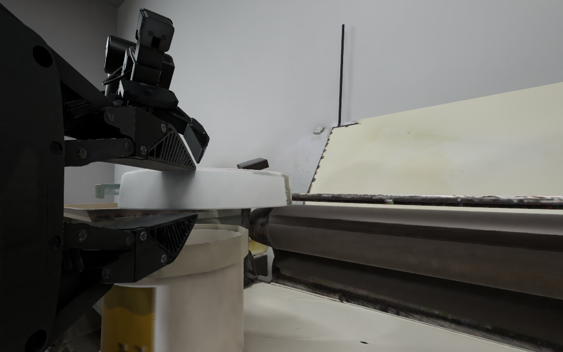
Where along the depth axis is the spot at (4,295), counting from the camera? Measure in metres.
About 0.053 m
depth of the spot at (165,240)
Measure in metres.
About 0.145 m
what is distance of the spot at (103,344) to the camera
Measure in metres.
About 0.238 m
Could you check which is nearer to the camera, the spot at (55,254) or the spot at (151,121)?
The spot at (55,254)
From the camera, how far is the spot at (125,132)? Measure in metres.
About 0.113 m
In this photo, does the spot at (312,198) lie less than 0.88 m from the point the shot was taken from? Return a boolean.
True
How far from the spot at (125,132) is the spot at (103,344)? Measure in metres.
About 0.237 m
